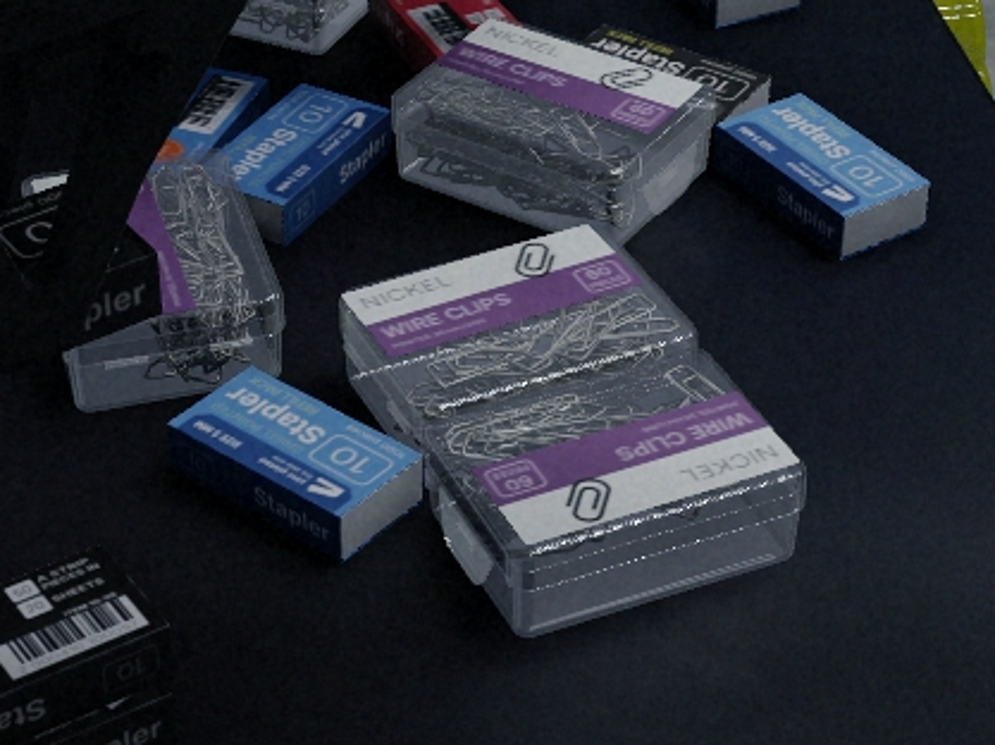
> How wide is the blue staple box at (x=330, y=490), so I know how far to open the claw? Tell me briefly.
The width of the blue staple box at (x=330, y=490) is 0.030 m.
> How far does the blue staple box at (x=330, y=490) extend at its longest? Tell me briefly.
The actual length of the blue staple box at (x=330, y=490) is close to 0.053 m.
